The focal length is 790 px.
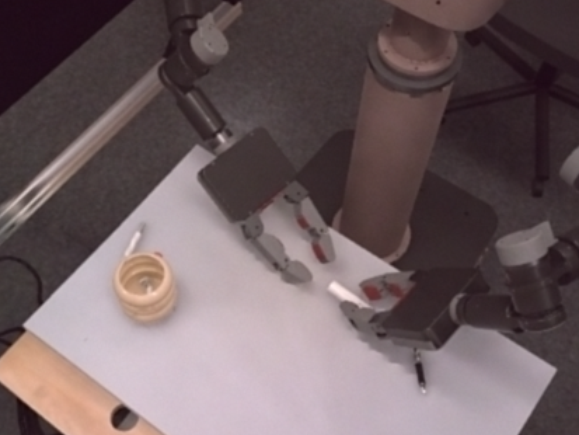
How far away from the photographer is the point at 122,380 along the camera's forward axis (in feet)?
4.35

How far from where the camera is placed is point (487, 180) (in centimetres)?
232.5

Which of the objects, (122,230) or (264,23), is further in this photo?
(264,23)

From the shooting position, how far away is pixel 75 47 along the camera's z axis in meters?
2.52

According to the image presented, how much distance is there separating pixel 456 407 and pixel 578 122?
1409 mm

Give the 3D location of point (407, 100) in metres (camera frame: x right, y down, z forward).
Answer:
(0.204, -0.203, 1.388)

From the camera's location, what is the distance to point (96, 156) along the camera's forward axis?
232.8 cm

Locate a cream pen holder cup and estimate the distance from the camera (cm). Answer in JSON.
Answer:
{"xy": [145, 305], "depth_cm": 130.9}

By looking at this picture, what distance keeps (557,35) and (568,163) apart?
93.3cm

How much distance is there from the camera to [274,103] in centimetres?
245.4

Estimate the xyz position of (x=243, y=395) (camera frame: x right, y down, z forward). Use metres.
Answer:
(-0.079, 0.302, 1.322)

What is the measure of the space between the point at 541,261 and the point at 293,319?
521 mm

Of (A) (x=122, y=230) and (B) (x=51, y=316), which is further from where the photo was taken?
(A) (x=122, y=230)

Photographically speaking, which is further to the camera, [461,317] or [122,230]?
[122,230]

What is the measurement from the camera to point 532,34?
1.99 meters

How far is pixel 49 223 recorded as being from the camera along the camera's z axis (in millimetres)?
2201

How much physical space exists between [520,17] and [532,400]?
42.11 inches

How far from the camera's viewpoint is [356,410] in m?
1.31
